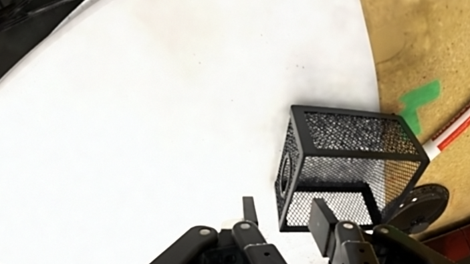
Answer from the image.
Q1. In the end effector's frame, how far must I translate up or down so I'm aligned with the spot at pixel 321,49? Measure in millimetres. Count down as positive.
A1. -107

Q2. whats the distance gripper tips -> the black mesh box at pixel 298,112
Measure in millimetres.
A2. 83

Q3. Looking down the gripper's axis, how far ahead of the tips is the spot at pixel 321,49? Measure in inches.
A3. 1.7

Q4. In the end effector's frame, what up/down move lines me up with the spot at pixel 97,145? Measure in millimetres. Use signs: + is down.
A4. -24

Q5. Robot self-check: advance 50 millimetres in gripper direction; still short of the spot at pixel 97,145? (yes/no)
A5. yes

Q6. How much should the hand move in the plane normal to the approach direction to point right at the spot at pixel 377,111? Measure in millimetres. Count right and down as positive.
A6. [100, -62]

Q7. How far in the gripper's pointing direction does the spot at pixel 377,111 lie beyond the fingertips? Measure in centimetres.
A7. 7.0

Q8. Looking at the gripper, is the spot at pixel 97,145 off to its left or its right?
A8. left

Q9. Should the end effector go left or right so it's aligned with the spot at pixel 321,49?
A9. right

